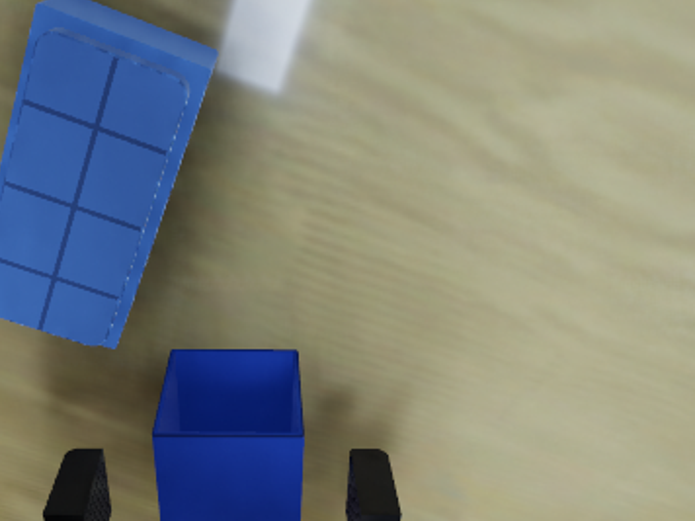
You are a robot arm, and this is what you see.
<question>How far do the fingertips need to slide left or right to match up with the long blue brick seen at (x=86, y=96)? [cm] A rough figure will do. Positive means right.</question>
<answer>-2</answer>
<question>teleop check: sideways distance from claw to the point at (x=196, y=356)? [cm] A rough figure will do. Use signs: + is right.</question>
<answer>-1</answer>
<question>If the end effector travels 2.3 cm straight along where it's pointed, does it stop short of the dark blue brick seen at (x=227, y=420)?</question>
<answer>yep</answer>
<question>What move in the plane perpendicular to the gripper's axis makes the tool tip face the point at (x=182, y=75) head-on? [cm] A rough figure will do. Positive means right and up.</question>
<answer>(-1, +8)</answer>
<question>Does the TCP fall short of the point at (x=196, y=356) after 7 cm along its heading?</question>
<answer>nope</answer>
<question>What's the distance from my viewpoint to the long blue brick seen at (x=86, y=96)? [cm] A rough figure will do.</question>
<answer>12</answer>
